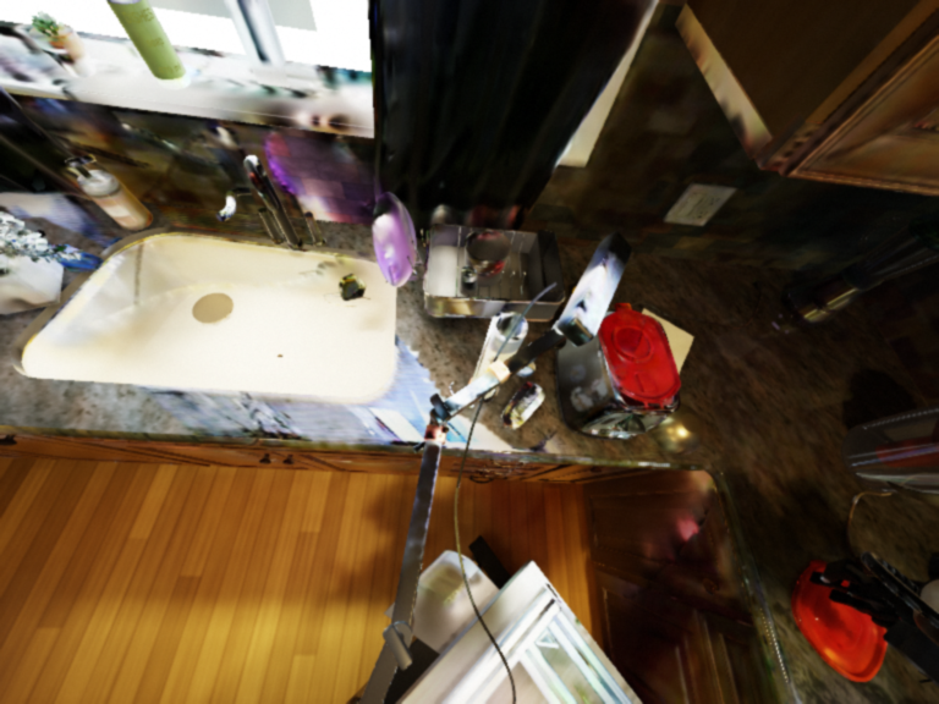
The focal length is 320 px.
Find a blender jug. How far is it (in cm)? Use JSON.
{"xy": [917, 253], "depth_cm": 71.0}
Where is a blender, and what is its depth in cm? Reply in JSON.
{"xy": [799, 302], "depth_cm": 91.9}
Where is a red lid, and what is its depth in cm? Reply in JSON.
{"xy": [633, 347], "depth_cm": 60.5}
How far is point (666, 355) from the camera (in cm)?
60.3
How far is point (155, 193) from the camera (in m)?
0.849
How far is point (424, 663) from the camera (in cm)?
105.7
